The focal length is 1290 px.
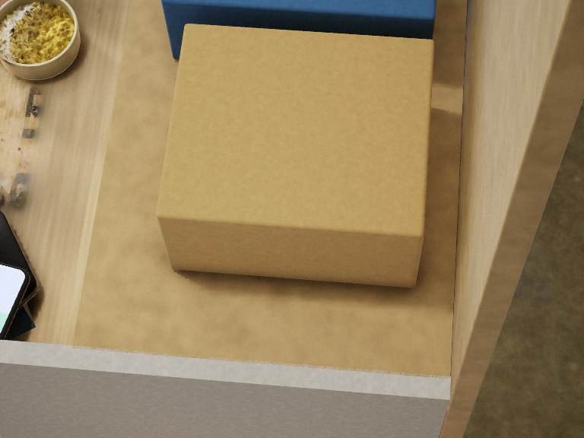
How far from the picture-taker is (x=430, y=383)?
63.6cm

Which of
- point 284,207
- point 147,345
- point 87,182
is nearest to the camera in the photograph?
point 284,207

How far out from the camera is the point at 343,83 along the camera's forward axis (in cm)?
63.2

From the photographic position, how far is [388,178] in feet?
2.000

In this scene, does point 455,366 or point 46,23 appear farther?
point 46,23

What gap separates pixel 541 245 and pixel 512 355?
0.567 ft

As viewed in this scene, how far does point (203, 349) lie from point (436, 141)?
16.8 cm

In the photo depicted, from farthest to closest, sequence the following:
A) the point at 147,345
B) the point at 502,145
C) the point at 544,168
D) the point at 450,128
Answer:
the point at 450,128
the point at 147,345
the point at 502,145
the point at 544,168

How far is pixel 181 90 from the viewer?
0.632 meters

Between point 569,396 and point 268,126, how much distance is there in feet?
4.020

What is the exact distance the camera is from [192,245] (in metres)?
0.632

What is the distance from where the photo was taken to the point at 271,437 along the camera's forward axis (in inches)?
28.70

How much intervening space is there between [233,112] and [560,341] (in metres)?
1.243

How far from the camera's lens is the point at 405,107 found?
62.5cm

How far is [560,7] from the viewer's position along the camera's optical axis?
1.089 feet

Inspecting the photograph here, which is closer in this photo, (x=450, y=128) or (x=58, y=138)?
(x=450, y=128)

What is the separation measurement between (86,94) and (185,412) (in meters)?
0.391

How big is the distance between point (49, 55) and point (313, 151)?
457 millimetres

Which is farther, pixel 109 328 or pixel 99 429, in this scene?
pixel 99 429

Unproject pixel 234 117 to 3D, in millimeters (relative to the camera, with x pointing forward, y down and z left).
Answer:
(626, -49, 28)

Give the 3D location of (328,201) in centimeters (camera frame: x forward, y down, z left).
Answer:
(60.5, -0.8, -1.7)

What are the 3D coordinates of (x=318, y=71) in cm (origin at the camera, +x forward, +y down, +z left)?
(63.5, -7.3, -1.3)

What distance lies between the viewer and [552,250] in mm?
1839
